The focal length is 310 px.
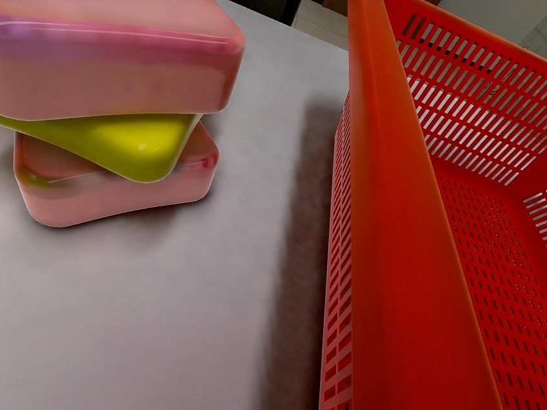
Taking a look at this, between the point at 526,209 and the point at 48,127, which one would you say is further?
the point at 526,209

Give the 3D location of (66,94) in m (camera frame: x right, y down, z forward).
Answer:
(-0.065, -0.035, 0.093)

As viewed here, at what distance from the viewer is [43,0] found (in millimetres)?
83

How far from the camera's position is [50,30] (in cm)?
7.9

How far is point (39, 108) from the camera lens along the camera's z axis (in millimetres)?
92

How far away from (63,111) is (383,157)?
9.9 cm

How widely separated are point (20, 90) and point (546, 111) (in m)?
0.34

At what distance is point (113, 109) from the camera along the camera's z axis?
4.20 inches

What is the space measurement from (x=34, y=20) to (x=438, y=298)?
11.3cm

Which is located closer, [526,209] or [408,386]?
[408,386]

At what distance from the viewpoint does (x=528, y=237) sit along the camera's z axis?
27.4cm

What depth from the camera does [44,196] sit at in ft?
0.39

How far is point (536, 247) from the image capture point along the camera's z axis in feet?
0.87

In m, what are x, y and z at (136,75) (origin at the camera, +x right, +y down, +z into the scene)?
(-0.046, -0.044, 0.102)

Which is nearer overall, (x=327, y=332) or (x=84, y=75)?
(x=84, y=75)

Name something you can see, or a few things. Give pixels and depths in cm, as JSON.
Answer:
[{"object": "red basket", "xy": [435, 329], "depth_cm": 4.9}]

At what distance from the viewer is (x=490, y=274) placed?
228 millimetres

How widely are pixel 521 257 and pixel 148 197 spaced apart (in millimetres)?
279
